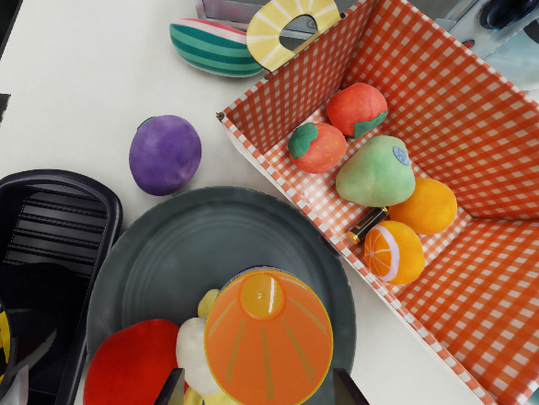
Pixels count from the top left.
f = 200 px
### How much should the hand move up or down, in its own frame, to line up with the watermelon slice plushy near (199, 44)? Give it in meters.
0.293 m up

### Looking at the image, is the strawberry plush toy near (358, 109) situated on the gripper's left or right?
right

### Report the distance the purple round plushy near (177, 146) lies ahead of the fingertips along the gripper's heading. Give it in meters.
0.040 m

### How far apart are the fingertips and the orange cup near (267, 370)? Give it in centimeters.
2.1 cm

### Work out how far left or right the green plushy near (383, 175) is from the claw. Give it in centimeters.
11.0 cm to the right

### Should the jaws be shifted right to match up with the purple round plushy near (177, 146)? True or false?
false

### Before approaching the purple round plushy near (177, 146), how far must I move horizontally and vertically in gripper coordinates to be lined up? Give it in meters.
0.072 m to the left and 0.165 m up

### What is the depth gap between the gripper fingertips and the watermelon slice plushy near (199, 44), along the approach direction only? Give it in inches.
2.3 in

